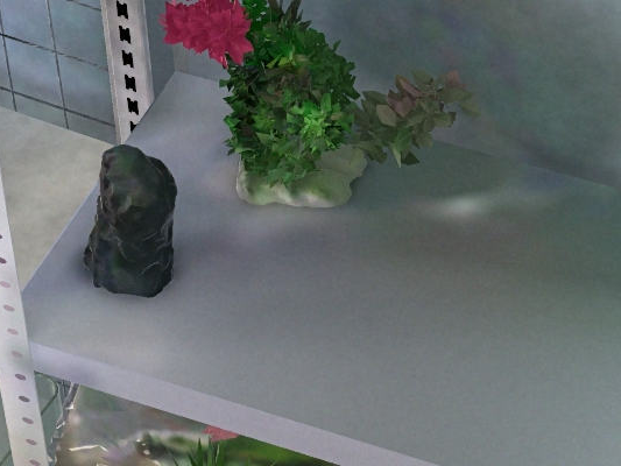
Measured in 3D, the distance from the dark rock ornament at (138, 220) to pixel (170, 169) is 0.5 ft.
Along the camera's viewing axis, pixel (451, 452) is 5.5 ft out.
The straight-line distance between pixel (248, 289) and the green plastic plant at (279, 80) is 0.5 ft.
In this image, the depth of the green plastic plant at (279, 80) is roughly 5.8 ft.
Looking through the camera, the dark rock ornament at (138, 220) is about 5.7 ft away.
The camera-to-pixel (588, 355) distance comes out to 5.7 ft.
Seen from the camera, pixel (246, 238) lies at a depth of 6.0 ft.
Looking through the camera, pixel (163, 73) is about 6.4 ft away.
